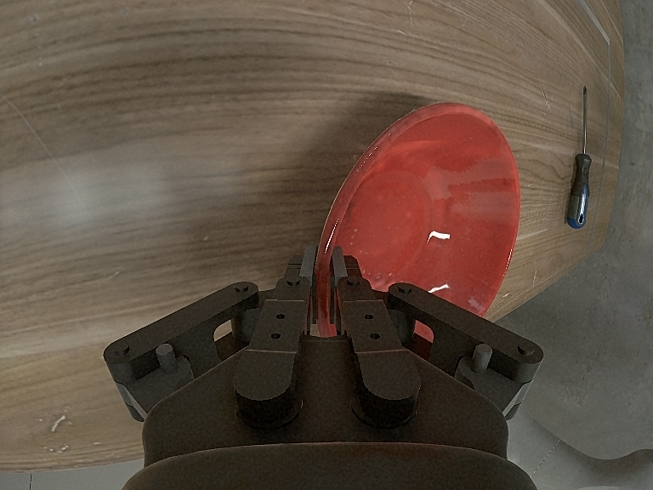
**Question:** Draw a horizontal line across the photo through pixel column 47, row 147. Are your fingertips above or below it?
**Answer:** below

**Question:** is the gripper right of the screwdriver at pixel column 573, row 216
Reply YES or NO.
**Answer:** NO

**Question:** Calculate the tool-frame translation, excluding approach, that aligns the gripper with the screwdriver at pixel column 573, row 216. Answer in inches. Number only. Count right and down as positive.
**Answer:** (14.5, 1.1)

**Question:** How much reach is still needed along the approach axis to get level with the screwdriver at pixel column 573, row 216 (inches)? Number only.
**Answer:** 8.6

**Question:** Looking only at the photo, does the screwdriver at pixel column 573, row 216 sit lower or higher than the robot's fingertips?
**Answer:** higher

